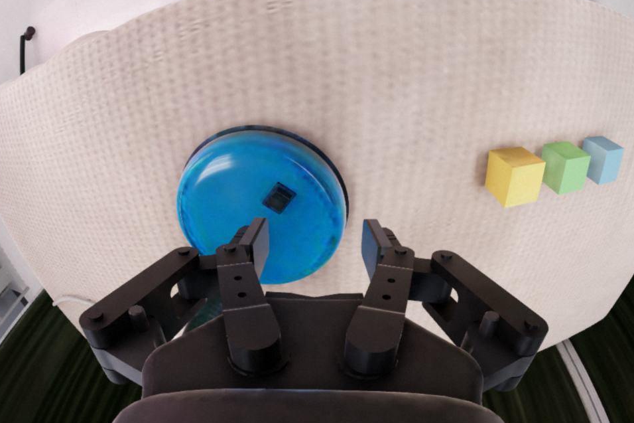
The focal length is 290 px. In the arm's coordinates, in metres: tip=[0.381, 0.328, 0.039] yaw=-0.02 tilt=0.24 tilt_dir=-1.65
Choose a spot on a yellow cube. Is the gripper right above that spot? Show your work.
Yellow cube: at (504, 166)
Going straight down, the gripper lands at: (317, 194)
Gap right in the image ≈ 0.140 m
Gap up in the image ≈ 0.025 m
Image right, in the arm's axes = (cos(yaw), sin(yaw)) = (cos(-0.02), sin(-0.02)) = (1.000, -0.020)
Image up, in the arm's axes = (-sin(yaw), cos(yaw)) = (0.020, 1.000)
Move = gap right × image right + gap up × image up = 0.140 × (1.000, -0.020) + 0.025 × (0.020, 1.000) = (0.141, 0.022) m
Target = tip + move = (0.381, 0.328) + (0.141, 0.022) = (0.522, 0.350) m
Distance to move = √(0.141² + 0.022²) = 0.143 m
Lined up (within 0.02 m)? 0.143 ≥ 0.02, so no
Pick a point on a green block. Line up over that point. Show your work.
Green block: at (558, 157)
Going straight down, the gripper lands at: (317, 194)
Gap right in the image ≈ 0.202 m
Gap up in the image ≈ 0.034 m
Image right, in the arm's axes = (cos(yaw), sin(yaw)) = (cos(-0.02), sin(-0.02)) = (1.000, -0.020)
Image up, in the arm's axes = (-sin(yaw), cos(yaw)) = (0.020, 1.000)
Move = gap right × image right + gap up × image up = 0.202 × (1.000, -0.020) + 0.034 × (0.020, 1.000) = (0.203, 0.030) m
Target = tip + move = (0.381, 0.328) + (0.203, 0.030) = (0.584, 0.358) m
Distance to move = √(0.203² + 0.030²) = 0.205 m
Already lined up (within 0.02 m)? 0.205 ≥ 0.02, so no
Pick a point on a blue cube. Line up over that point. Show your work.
Blue cube: at (601, 160)
Going straight down, the gripper lands at: (317, 194)
Gap right in the image ≈ 0.265 m
Gap up in the image ≈ 0.036 m
Image right, in the arm's axes = (cos(yaw), sin(yaw)) = (cos(-0.02), sin(-0.02)) = (1.000, -0.020)
Image up, in the arm's axes = (-sin(yaw), cos(yaw)) = (0.020, 1.000)
Move = gap right × image right + gap up × image up = 0.265 × (1.000, -0.020) + 0.036 × (0.020, 1.000) = (0.266, 0.031) m
Target = tip + move = (0.381, 0.328) + (0.266, 0.031) = (0.647, 0.359) m
Distance to move = √(0.266² + 0.031²) = 0.268 m
Already lined up (within 0.02 m)? 0.268 ≥ 0.02, so no
